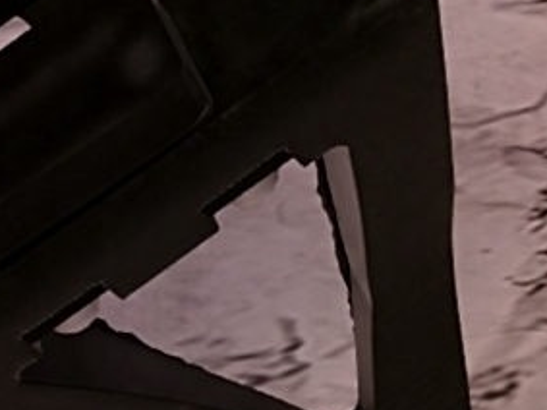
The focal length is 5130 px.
The spot at pixel 136,147 is at a depth of 18 inches.
Between the spot at pixel 316,41 and the spot at pixel 472,263, the one closer to the camera is the spot at pixel 316,41.
Of the spot at pixel 319,275 and the spot at pixel 103,124, the more remote from the camera is the spot at pixel 319,275.
Measured point to point, the spot at pixel 447,31 and the spot at pixel 316,41 are 10 inches apart.
Of the spot at pixel 447,31 and the spot at pixel 14,364, the one nearer the lens is the spot at pixel 14,364.
Going straight from the spot at pixel 472,263 to the spot at pixel 136,147 covers 8 inches.
The spot at pixel 14,364 lies at a distance from the spot at pixel 319,275 of about 8 inches.
